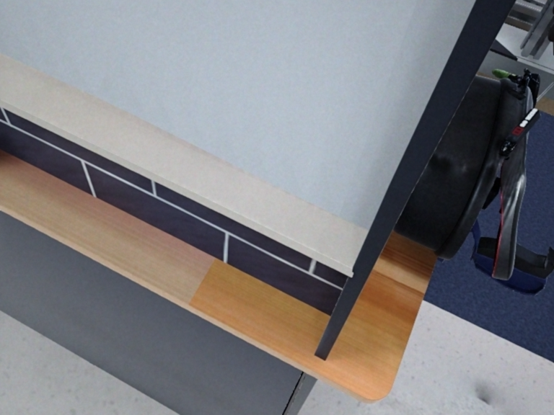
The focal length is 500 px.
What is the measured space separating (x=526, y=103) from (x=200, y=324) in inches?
12.10

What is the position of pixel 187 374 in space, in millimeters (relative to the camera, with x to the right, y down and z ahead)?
(-104, 194, 576)

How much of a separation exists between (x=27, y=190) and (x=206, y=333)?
0.627 feet

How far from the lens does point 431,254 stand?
1.354 ft

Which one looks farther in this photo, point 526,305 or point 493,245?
point 526,305

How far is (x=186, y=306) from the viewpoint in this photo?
1.218 ft

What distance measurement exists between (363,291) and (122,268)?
0.614 feet

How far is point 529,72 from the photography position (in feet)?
1.255

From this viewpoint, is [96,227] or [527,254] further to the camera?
[527,254]

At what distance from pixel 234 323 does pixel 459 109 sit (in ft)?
0.736

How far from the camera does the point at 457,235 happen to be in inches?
13.60

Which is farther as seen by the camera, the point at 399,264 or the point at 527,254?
the point at 527,254

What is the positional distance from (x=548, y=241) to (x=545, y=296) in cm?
14.4

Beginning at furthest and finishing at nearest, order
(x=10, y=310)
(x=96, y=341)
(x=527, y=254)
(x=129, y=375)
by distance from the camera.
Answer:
(x=10, y=310) → (x=129, y=375) → (x=96, y=341) → (x=527, y=254)

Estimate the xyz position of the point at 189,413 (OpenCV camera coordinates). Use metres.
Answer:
(-0.135, 0.317, 0.762)

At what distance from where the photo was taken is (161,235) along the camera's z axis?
39.8cm

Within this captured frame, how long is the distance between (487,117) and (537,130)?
1087 mm

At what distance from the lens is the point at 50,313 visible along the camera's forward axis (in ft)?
2.238

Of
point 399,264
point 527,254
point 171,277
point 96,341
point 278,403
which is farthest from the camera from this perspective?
point 96,341

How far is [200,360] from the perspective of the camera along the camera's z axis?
0.504 meters

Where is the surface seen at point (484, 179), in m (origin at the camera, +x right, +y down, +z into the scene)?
(0.138, -0.018, 0.330)

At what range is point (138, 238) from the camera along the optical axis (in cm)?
39.4

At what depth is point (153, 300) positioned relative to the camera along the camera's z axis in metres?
0.432
